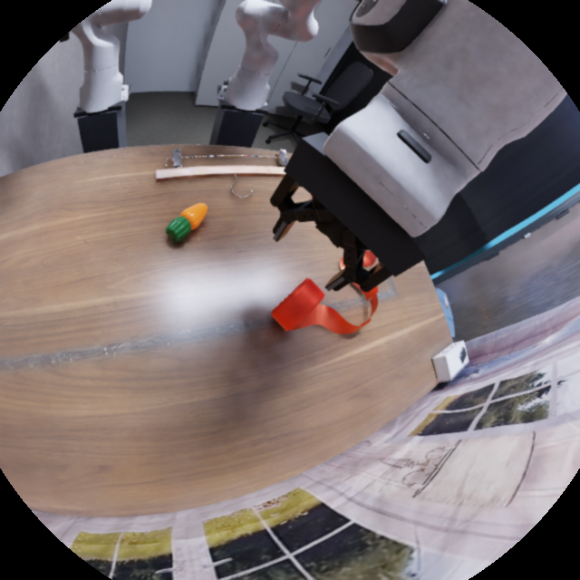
Q: Need depth of the white box at (452,353) from the camera.
A: roughly 49.8 centimetres
Q: If you measured straight from the wooden hanger at (225,171) to the red orange ribbon at (303,305) with a ruler, what would you get?
A: roughly 35.3 centimetres
Q: How far is the white box at (452,353) located from the point at (361,397)?
A: roughly 30.9 centimetres
Q: At what distance from the camera does the wooden hanger at (225,171) appear?
A: roughly 46.2 centimetres
Q: Is the toy carrot at (197,213) more distant from the camera than 20 centimetres? Return a boolean.
A: true
Q: I'd like to know which is nearer the camera: the point at (479,280) or the red orange ribbon at (303,305).
A: the red orange ribbon at (303,305)
Q: How far does the point at (361,397) lie from the point of view of this shot?
A: roughly 40.3 centimetres
